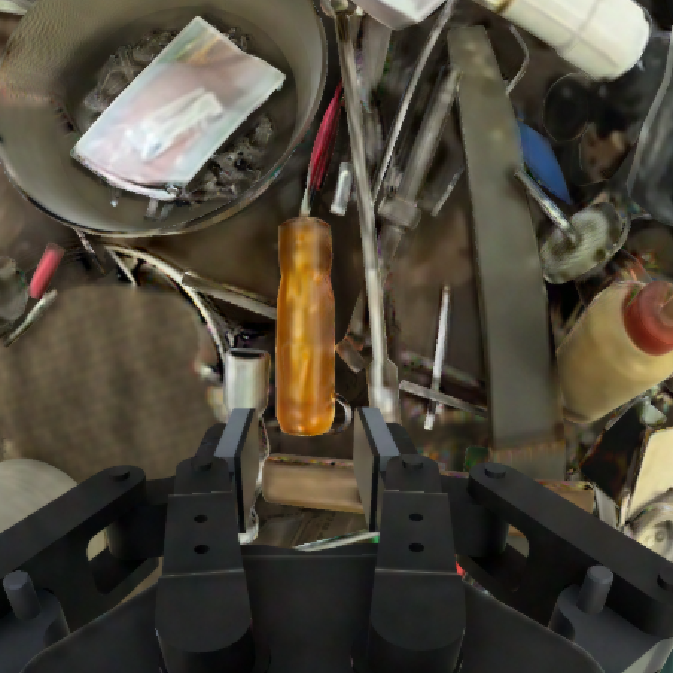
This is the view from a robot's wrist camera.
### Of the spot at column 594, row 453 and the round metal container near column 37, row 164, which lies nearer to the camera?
The closer one is the round metal container near column 37, row 164.

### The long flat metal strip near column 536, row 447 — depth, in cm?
21.2 centimeters, roughly.

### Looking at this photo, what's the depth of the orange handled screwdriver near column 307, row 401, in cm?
20.8 centimeters from the camera.

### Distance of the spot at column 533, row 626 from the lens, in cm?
Looks like 6.2 centimeters.

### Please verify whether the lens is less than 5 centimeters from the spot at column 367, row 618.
no

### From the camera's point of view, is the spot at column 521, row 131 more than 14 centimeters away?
yes

